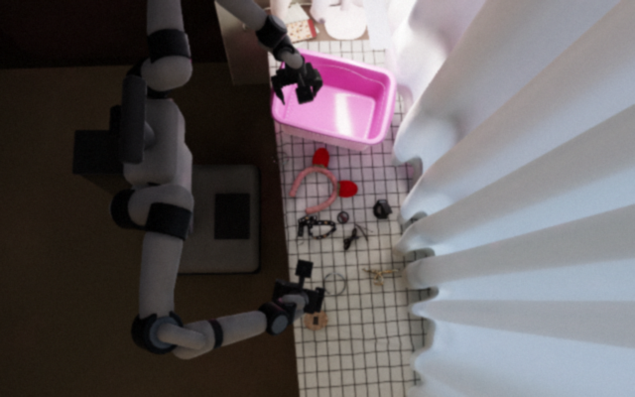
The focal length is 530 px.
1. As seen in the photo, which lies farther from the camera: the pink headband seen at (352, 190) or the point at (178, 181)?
pink headband seen at (352, 190)
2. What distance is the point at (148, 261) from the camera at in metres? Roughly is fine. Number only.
1.1
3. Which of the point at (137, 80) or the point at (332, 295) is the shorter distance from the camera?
point at (137, 80)
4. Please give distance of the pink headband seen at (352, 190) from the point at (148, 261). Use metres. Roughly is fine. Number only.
0.8
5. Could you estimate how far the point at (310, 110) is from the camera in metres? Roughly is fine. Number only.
1.8
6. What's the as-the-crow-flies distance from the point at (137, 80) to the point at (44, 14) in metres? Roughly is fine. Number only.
1.3
